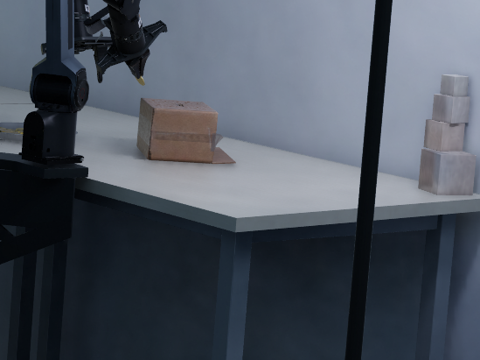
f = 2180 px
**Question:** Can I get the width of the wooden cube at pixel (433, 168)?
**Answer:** Probably around 0.11 metres.

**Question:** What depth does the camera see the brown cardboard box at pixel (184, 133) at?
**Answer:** About 4.34 metres from the camera.

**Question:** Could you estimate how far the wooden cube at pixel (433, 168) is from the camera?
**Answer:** That's 4.21 metres.

